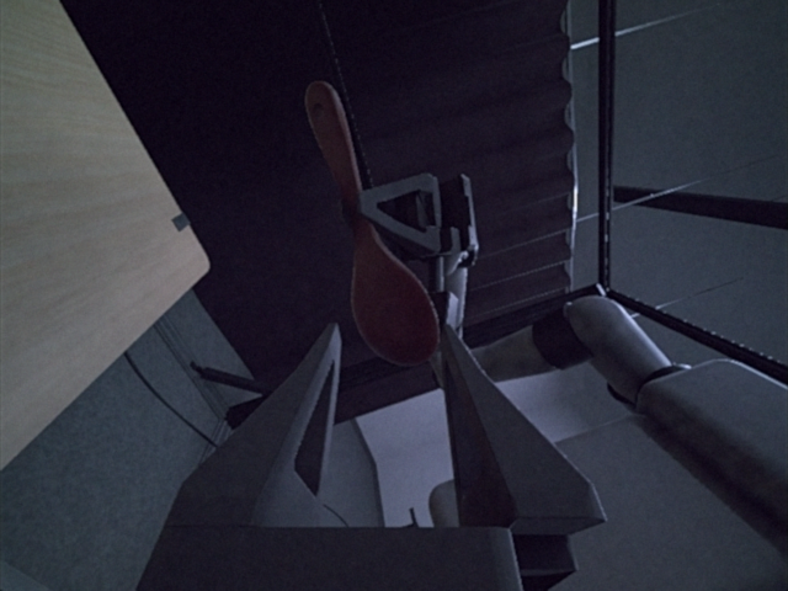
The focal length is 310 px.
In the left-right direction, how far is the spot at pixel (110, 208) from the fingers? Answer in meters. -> Left 0.319 m
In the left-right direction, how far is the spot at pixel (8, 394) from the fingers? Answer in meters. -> Left 0.257 m
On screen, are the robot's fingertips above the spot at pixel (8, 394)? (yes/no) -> Yes
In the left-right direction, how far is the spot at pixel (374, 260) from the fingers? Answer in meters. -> Left 0.012 m
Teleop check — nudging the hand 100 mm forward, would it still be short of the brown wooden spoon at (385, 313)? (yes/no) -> No
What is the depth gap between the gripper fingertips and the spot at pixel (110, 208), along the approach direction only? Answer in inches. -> 9.1 in
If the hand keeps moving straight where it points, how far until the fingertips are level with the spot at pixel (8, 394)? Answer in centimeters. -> 1.4 cm
